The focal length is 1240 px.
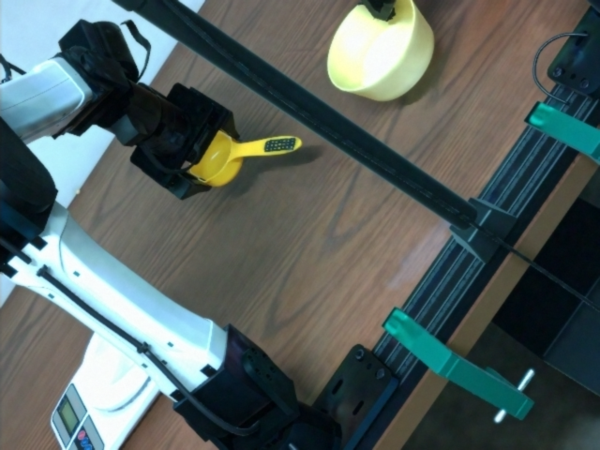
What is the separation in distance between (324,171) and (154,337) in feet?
1.332

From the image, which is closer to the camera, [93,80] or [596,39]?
[596,39]

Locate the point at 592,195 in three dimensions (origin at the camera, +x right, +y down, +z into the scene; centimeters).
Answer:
(49.5, -5.0, 209.3)

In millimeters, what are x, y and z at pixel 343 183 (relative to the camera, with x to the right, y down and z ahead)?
(47, -45, 1348)

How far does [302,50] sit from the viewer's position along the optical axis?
1.527 meters

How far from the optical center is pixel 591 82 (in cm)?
109.6

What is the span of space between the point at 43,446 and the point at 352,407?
0.571 metres

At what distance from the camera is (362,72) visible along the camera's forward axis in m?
1.331

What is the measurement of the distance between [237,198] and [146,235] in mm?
174

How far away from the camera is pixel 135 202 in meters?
1.658

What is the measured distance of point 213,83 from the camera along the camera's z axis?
5.408 feet

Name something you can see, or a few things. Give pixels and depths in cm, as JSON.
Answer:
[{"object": "pale yellow bowl", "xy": [371, 70], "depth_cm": 132.6}]

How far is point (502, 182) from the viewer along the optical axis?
3.748 ft

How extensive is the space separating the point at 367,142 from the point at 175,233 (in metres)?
0.580

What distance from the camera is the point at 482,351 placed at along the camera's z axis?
2.116 m

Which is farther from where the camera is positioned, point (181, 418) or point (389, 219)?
point (181, 418)

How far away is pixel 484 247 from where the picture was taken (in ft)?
3.613

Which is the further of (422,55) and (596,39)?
(422,55)
